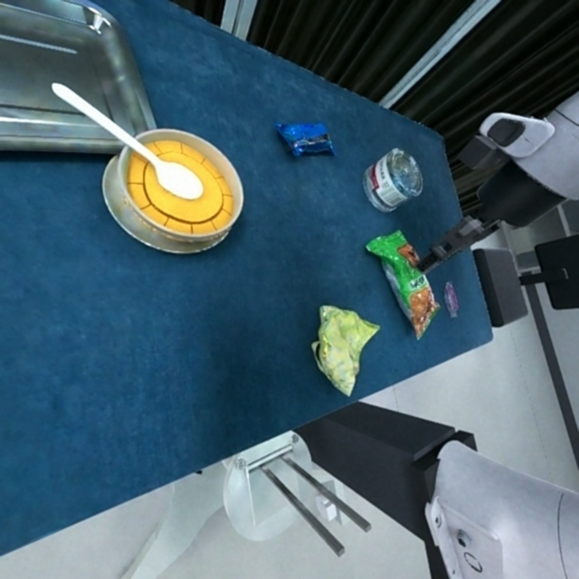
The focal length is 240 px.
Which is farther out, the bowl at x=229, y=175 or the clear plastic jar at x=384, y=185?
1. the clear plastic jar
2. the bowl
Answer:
1
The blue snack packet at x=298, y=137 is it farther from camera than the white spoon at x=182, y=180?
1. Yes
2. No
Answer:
1
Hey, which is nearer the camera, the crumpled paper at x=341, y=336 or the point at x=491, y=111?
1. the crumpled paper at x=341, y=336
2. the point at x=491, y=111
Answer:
1
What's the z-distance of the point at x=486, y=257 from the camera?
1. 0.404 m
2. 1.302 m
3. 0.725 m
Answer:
2
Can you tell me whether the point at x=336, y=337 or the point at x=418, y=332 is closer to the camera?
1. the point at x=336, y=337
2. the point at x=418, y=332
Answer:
1
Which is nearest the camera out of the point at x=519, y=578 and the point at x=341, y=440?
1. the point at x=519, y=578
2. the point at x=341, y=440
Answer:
1
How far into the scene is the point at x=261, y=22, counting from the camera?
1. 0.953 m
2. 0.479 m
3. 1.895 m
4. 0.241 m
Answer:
2
